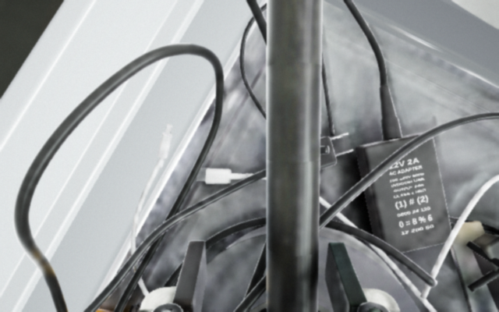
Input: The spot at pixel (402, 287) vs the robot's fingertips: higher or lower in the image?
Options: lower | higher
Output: lower
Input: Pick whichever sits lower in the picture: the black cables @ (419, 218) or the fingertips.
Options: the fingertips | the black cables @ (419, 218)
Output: the fingertips
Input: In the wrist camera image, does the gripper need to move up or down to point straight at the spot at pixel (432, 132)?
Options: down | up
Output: up
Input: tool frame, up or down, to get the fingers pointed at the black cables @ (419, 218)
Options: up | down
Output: down
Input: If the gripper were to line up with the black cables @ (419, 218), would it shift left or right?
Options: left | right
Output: right
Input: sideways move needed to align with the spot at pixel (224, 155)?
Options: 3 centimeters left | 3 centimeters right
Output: 3 centimeters left
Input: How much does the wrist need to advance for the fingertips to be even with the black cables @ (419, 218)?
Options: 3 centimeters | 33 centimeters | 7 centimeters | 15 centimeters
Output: 7 centimeters
